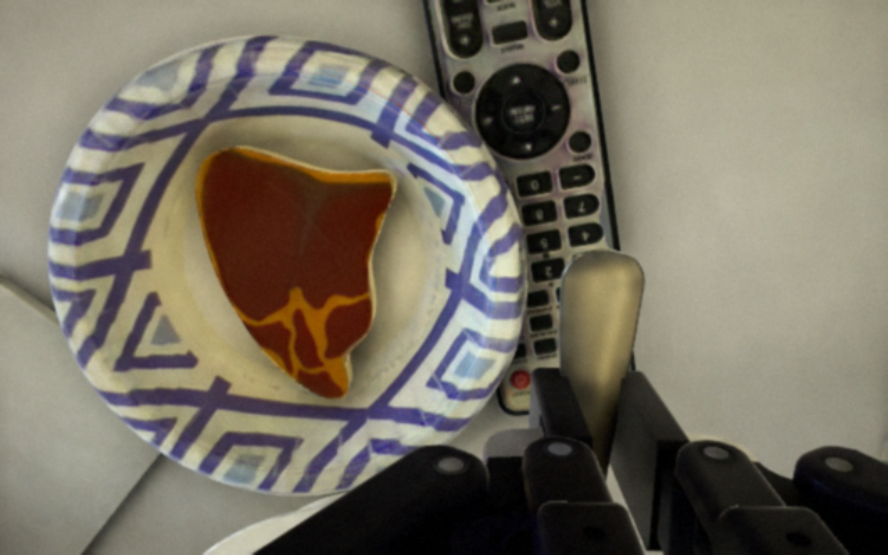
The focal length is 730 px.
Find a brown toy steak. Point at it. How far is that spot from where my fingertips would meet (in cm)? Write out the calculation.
Where the fingertips would meet: at (584, 407), depth ≈ 16.8 cm
Brown toy steak: at (285, 243), depth ≈ 24.8 cm
Ahead = object depth - fingertip depth = 24.8 - 16.8 = 8.0 cm
Right of the fingertips ≈ -8.6 cm
Down from the fingertips ≈ -4.1 cm
Total distance = √(ahead² + right² + down²) = √(8.0² + (-8.6)² + (-4.1)²) = 12.4 cm
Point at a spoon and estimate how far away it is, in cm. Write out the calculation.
Pixel: (618, 283)
Edges: (559, 356), (629, 368)
Span in the image = √((629 - 559)² + (368 - 356)²) = 71 px
Real span ≈ 1.6 cm
Distance from the camera = focal length × real span / span in the image = 730 × 1.6 / 71 = 16.5 cm
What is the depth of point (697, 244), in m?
0.267
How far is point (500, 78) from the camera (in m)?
0.230
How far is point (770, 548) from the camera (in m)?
0.090
